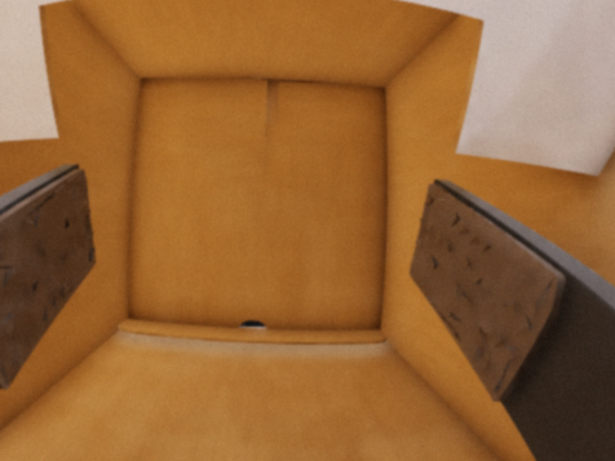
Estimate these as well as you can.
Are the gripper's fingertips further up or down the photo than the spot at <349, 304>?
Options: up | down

up

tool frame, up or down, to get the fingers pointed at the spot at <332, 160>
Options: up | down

down

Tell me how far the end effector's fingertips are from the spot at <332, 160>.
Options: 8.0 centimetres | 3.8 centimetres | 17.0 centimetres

17.0 centimetres

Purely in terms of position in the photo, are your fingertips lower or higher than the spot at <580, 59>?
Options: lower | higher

lower

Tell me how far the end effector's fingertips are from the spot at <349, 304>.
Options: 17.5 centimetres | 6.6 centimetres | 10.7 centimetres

17.5 centimetres

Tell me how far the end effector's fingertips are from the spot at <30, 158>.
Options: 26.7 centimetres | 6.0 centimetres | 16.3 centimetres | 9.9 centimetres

9.9 centimetres

